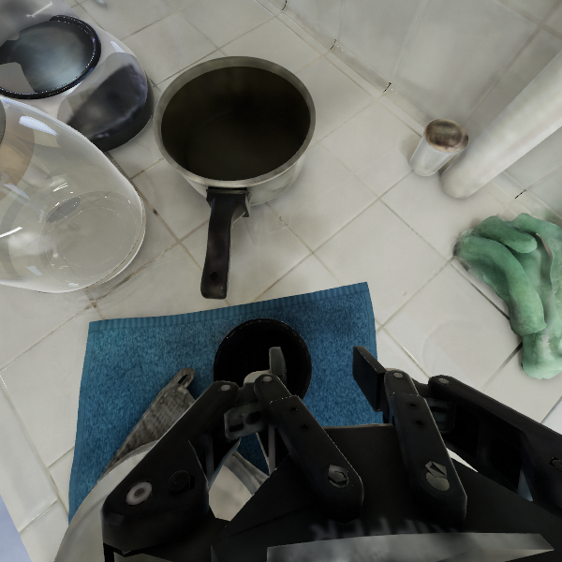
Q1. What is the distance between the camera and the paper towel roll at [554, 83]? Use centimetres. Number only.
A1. 17.3

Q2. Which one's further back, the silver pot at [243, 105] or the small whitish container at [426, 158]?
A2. silver pot

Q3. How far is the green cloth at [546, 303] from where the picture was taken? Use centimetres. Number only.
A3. 24.0

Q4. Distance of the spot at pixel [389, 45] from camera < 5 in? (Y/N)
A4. N

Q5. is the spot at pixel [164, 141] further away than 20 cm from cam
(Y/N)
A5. Y

